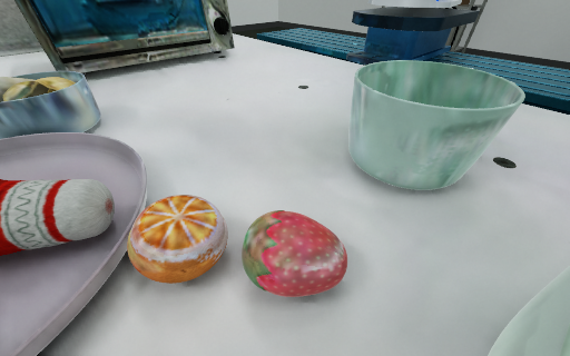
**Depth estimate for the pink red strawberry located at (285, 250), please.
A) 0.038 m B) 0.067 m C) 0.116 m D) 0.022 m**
C

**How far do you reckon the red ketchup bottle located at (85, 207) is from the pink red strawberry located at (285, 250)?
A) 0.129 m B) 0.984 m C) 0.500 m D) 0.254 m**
A

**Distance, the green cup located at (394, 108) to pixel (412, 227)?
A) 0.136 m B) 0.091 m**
B

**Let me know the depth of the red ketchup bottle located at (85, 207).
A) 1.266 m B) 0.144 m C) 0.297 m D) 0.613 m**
B

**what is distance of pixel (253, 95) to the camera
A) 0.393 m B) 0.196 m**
A

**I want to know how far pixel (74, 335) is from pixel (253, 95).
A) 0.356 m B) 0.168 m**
A

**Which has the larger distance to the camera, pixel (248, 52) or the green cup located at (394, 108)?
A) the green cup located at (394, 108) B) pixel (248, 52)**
B

